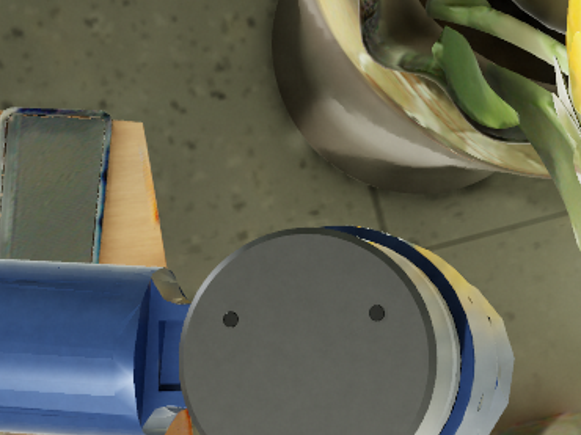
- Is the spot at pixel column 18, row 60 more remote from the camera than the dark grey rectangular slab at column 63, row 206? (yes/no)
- Yes.
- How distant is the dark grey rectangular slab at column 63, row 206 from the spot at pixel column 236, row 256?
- Looks like 2.0 feet.
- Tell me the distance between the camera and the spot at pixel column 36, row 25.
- Maybe 6.7 feet.
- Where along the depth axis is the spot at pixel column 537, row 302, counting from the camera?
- 6.8 feet.
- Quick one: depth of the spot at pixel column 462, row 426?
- About 2.3 feet.
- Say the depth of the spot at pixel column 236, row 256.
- 2.2 feet.
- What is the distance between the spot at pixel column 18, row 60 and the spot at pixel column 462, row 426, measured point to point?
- Roughly 4.6 feet in a straight line.
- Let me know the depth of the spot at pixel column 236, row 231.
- Maybe 6.7 feet.
